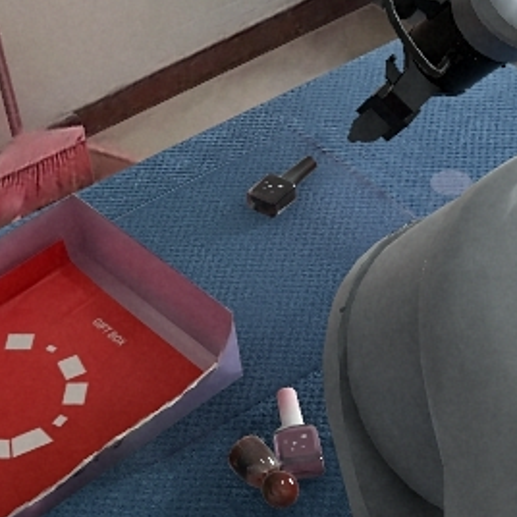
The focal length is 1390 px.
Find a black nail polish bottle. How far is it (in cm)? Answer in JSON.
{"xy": [269, 197], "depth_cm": 129.3}
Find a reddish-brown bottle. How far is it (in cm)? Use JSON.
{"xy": [259, 463], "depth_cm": 102.9}
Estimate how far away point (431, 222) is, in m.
0.452
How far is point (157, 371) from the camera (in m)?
1.154
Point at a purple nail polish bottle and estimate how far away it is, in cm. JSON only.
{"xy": [294, 448], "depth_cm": 104.6}
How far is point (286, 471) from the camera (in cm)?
103.9
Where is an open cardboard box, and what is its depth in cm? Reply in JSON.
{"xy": [197, 328], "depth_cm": 117.0}
